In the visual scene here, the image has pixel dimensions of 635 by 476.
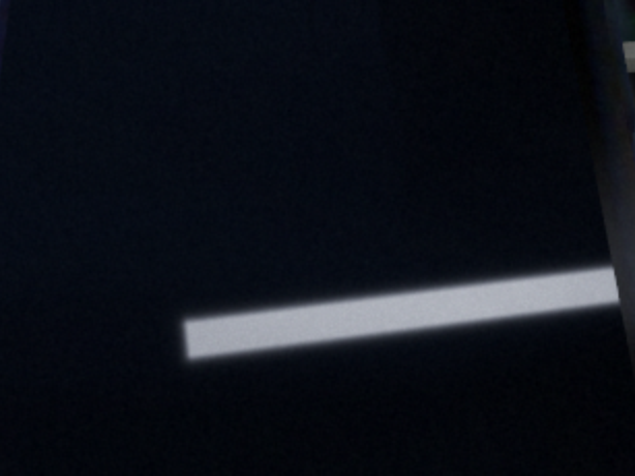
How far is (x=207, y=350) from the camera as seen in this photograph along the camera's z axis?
0.321 ft

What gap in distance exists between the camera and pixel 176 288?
0.10 meters

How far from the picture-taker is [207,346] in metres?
0.10

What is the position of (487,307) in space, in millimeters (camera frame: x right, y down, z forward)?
(16, 6, 101)

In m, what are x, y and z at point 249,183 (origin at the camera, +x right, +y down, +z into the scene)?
(-0.007, -0.005, 0.106)

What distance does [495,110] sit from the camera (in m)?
0.11

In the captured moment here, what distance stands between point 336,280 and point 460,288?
12 millimetres

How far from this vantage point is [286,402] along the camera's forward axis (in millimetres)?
96

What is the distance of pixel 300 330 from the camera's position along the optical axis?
3.90 inches

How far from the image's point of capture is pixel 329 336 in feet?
0.32

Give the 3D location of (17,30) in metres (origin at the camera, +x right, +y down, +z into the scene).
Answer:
(-0.031, -0.021, 0.114)

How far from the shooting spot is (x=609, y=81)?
0.375 ft

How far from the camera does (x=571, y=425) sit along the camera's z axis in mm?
96
